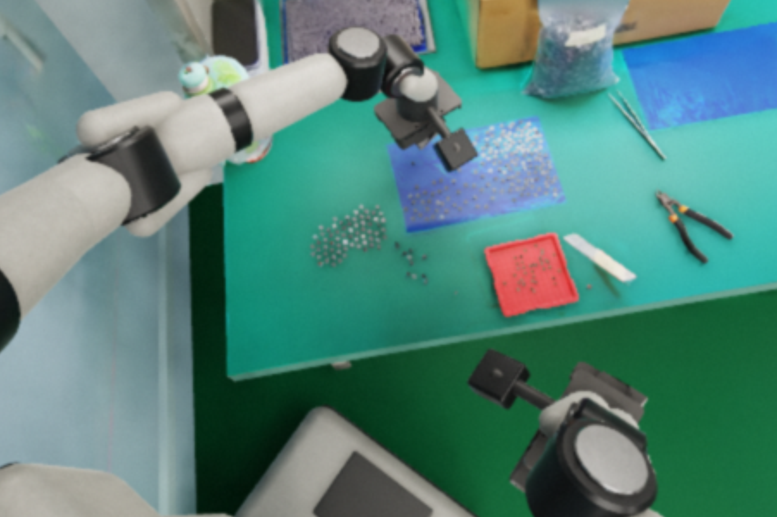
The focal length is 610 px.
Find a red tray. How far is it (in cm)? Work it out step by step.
Pixel: (521, 300)
Endpoints: (494, 283), (566, 265)
Size in the image = √((566 - 494)² + (283 - 265)²) = 74 px
Actual size ≈ 10.0 cm
Distance = focal length · actual size / size in the image = 610 · 10.0 / 74 = 82.4 cm
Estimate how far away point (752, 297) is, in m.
1.504
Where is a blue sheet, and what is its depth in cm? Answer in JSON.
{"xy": [729, 66], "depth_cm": 90.8}
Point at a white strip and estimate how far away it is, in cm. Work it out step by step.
Pixel: (596, 259)
Endpoints: (568, 236), (632, 280)
Size in the image = √((632 - 568)² + (280 - 236)²) = 78 px
Actual size ≈ 9.9 cm
Distance = focal length · actual size / size in the image = 610 · 9.9 / 78 = 77.4 cm
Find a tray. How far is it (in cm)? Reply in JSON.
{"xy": [421, 0], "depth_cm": 103.5}
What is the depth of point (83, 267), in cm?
116.1
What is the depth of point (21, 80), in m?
1.069
